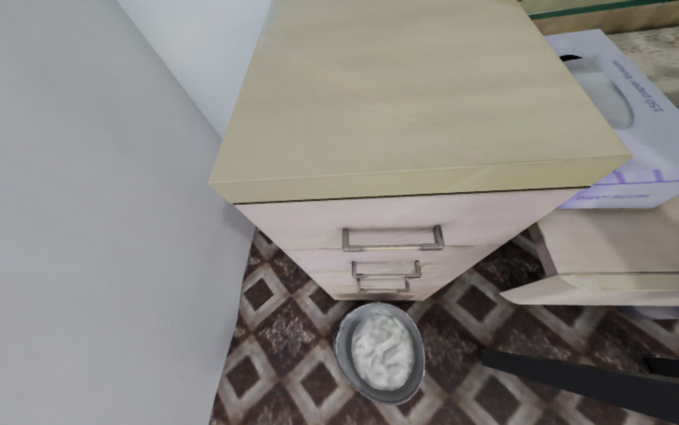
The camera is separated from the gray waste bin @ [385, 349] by 62.4 cm.
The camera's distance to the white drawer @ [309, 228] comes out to 27.0 cm.
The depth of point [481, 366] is 72.7 cm.
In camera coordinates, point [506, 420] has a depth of 66.2 cm.
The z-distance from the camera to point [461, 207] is 21.7 cm.
